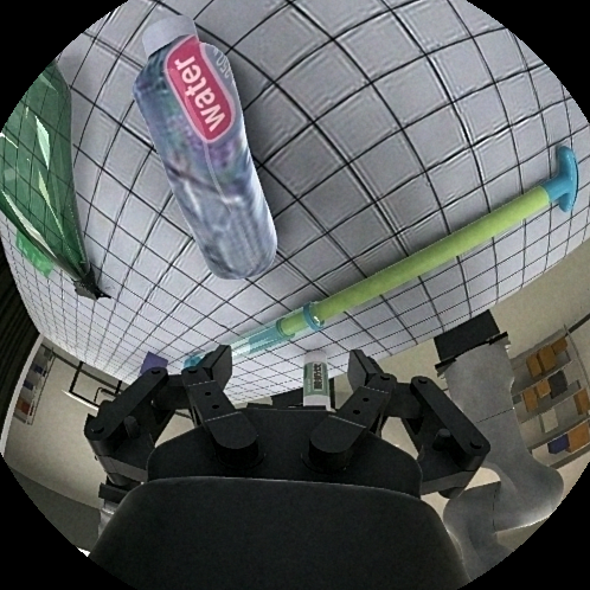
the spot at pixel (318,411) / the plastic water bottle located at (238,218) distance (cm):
11.1
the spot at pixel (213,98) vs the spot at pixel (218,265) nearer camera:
spot at pixel (213,98)
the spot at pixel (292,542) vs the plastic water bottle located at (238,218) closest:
spot at pixel (292,542)
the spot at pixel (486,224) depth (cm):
14.9
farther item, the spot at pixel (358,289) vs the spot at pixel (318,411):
spot at pixel (358,289)
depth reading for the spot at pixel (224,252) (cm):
14.6
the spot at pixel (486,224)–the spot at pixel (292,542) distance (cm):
23.3
